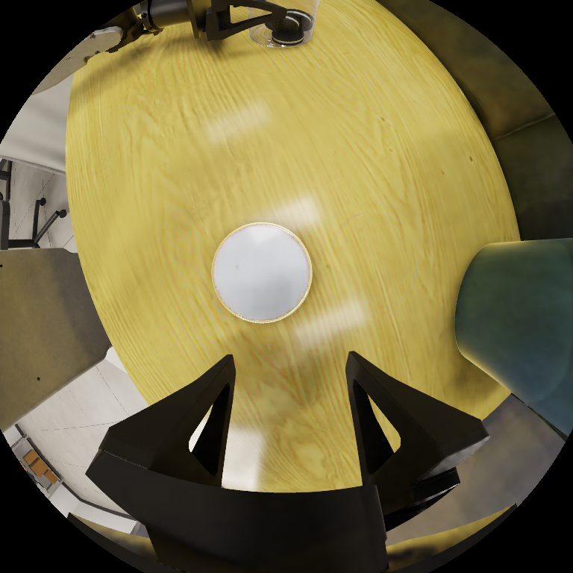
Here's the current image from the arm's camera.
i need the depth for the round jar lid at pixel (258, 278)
18 cm
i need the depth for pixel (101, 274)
19 cm
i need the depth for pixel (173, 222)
19 cm
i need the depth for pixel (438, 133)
18 cm
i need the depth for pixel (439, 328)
21 cm
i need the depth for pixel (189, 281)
20 cm
